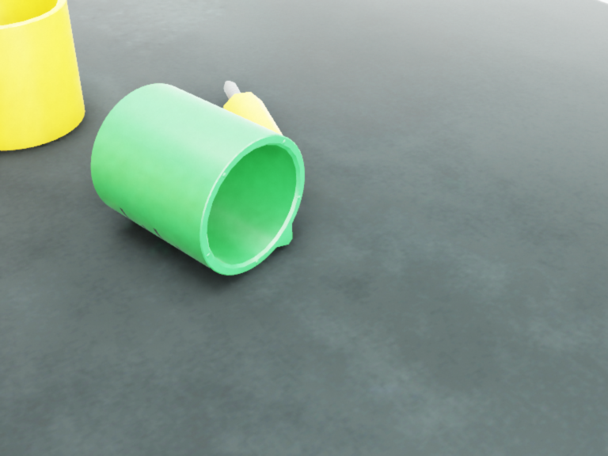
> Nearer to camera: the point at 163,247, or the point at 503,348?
The nearer one is the point at 503,348.
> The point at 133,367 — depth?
I'd say 17.8 centimetres.
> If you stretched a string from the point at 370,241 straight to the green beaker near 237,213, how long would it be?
Close to 4.0 centimetres.
